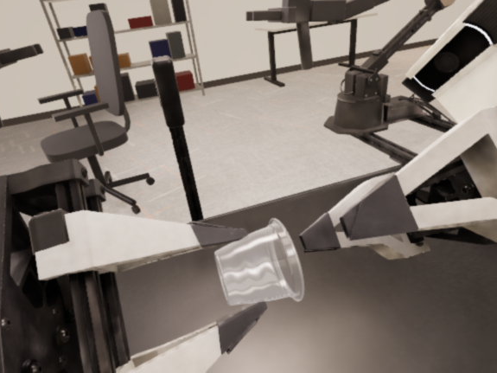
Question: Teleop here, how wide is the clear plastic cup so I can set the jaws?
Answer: 3.8 centimetres.

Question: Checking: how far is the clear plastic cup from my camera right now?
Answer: 14.4 centimetres.

